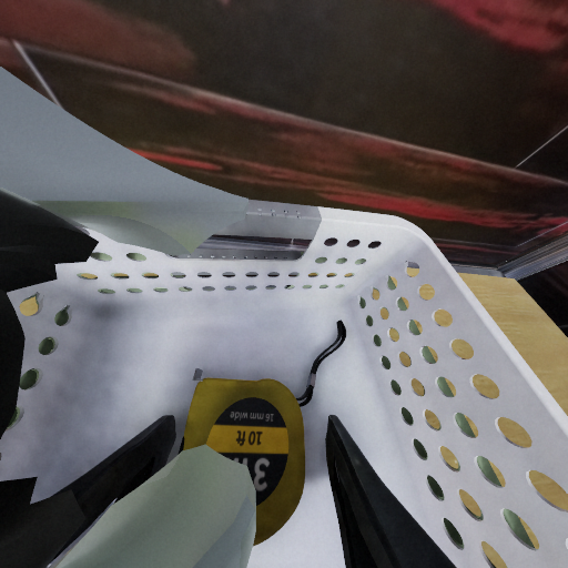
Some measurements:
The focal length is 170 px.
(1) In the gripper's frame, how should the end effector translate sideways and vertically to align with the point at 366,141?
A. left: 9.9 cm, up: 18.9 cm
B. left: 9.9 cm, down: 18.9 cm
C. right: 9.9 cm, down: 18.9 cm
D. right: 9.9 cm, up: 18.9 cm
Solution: D
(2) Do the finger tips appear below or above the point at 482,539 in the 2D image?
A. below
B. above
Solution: B
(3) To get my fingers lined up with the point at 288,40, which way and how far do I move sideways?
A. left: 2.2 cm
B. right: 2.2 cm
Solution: B
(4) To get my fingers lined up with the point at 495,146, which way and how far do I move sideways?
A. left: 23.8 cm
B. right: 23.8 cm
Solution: B
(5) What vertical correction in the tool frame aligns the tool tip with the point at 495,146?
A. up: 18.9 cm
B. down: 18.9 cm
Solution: A
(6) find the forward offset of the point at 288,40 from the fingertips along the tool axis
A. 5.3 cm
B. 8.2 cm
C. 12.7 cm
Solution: B
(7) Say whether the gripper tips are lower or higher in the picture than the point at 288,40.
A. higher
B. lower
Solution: B
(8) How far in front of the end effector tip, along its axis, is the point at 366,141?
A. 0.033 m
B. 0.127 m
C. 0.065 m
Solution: B
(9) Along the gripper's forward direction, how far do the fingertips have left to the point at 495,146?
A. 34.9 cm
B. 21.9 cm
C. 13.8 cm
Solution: C
